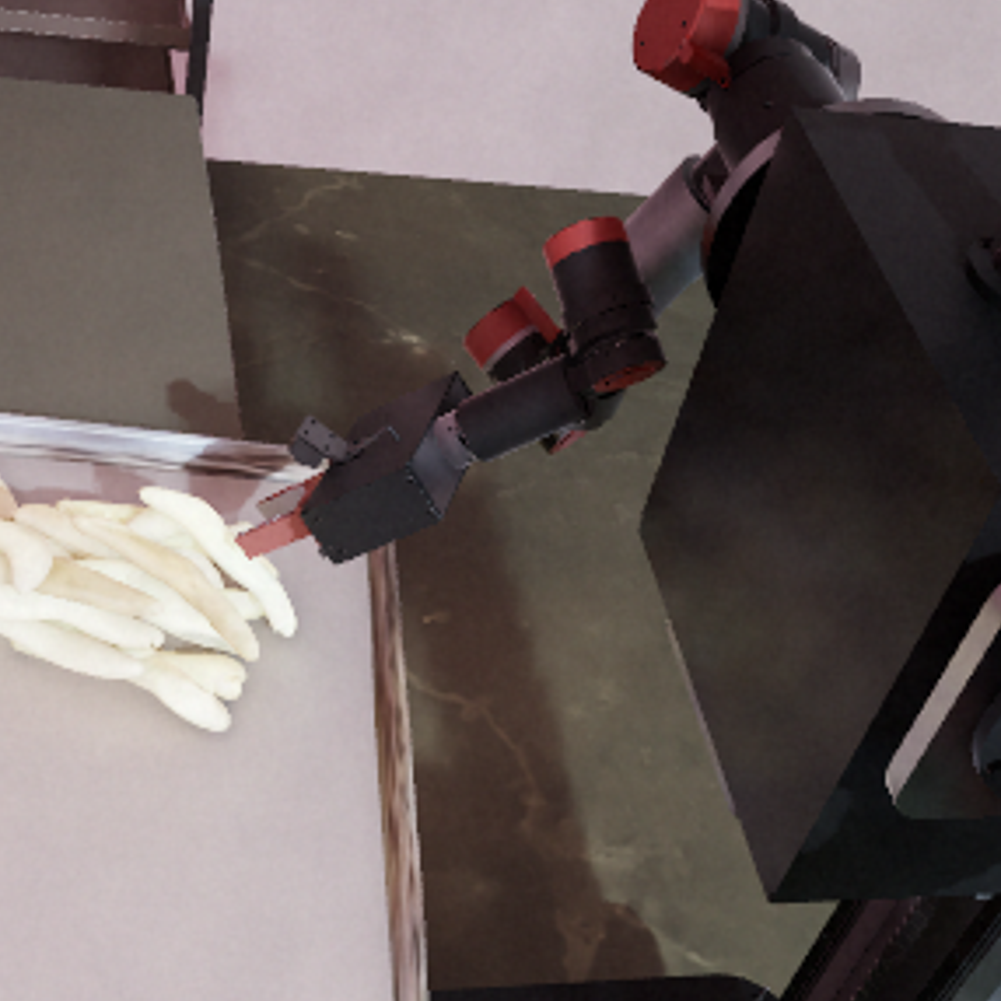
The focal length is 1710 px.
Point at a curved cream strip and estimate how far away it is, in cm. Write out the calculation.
Location: (218, 540)
Endpoints: (158, 486), (293, 617)
Apparent size = sqrt((293 - 158)**2 + (617 - 486)**2) = 188 px
Actual size ~ 13.6 cm
Depth = focal length * actual size / apparent size = 1710 * 13.6 / 188 = 123.7 cm
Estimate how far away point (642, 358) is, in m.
1.06
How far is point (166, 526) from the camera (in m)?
1.23
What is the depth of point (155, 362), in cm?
146.4
